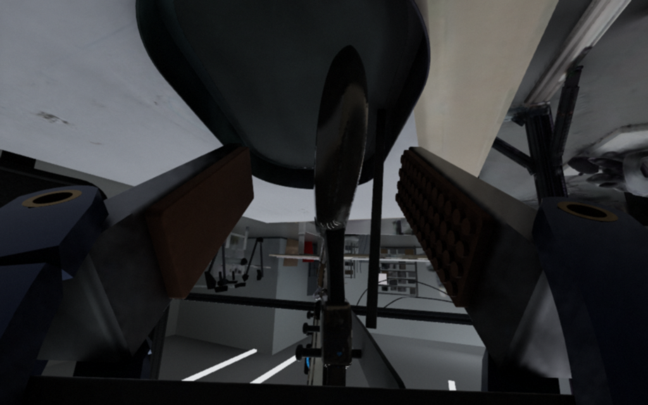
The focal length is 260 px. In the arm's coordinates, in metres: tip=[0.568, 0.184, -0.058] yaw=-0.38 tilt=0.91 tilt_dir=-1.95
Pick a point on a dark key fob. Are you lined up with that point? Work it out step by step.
Dark key fob: at (346, 114)
Where the gripper would land if lowered straight down: (327, 78)
Offset right in the image: about 0.008 m
Offset up in the image: about 0.007 m, ignoring height (the point only appears below the landing spot because of the viewpoint)
Image right, in the arm's axes = (cos(yaw), sin(yaw)) = (cos(-0.38), sin(-0.38)) = (0.929, -0.371)
Image up, in the arm's axes = (-sin(yaw), cos(yaw)) = (0.371, 0.929)
Move = offset right * image right + offset up * image up = 0.008 * (0.929, -0.371) + 0.007 * (0.371, 0.929) = (0.010, 0.004) m
Target = tip + move = (0.568, 0.184) + (0.010, 0.004) = (0.578, 0.188) m
Distance to move = sqrt(0.010^2 + 0.004^2) = 0.011 m
Lined up (within 0.02 m)? 0.011 < 0.02, so yes
